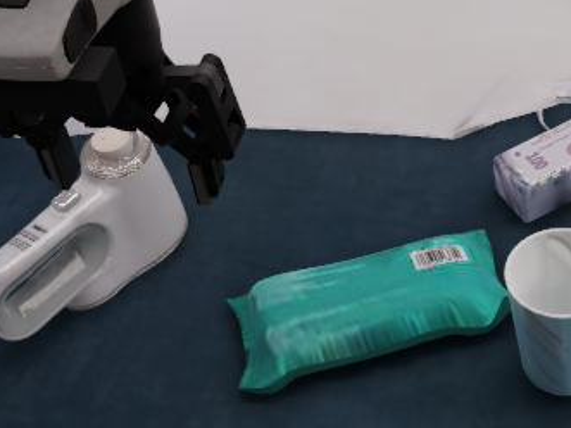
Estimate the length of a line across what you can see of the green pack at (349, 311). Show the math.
Physical size ≈ 19.4 cm
Edge pixels: (243, 342), (494, 271)
Apparent size = √((494 - 243)² + (342 - 271)²) = 261 px
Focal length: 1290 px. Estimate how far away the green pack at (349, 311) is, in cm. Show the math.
Depth = focal length · physical size / apparent size = 1290 · 19.4 / 261 = 95.9 cm
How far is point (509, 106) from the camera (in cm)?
113.0
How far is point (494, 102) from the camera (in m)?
1.13
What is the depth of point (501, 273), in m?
1.00
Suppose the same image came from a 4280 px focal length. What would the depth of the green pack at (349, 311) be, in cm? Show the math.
Depth = focal length · physical size / apparent size = 4280 · 19.4 / 261 = 318.1 cm
